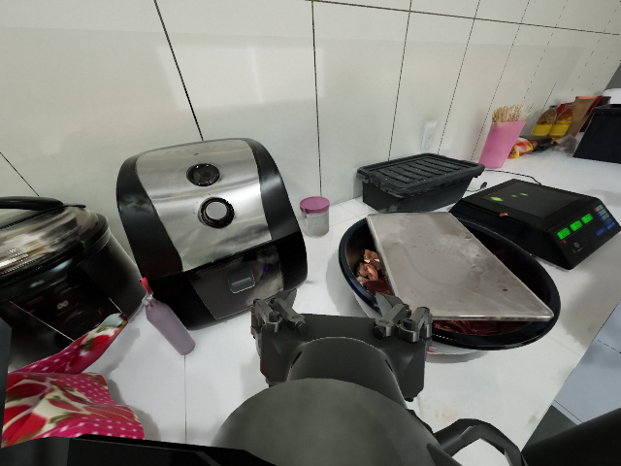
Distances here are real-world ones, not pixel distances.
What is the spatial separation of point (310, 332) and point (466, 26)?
1.276 meters

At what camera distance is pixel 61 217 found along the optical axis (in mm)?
378

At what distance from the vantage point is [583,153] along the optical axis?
115.6cm

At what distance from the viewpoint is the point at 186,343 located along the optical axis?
1.289ft

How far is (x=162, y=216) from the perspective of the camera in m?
0.331

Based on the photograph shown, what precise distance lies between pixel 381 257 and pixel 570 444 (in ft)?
2.245

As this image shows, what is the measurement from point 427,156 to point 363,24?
1.877 feet

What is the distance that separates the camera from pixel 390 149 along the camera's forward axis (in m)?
0.908

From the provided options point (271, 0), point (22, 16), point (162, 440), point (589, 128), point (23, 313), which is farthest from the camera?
point (589, 128)

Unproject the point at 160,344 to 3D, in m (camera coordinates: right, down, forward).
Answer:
(-0.322, 0.238, 0.430)

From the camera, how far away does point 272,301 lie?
0.160 m

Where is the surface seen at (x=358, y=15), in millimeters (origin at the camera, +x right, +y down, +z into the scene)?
(144, -651, 598)

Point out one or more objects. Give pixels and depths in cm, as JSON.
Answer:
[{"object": "metal scale pan", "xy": [441, 243], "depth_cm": 44.8}, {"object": "black box lid", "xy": [447, 168], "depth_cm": 79.6}]

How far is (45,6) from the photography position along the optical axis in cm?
35.7

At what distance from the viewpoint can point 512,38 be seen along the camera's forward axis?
3.132ft

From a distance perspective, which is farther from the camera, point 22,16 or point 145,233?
point 22,16

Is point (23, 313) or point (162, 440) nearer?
point (162, 440)

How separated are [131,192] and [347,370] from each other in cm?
41.2
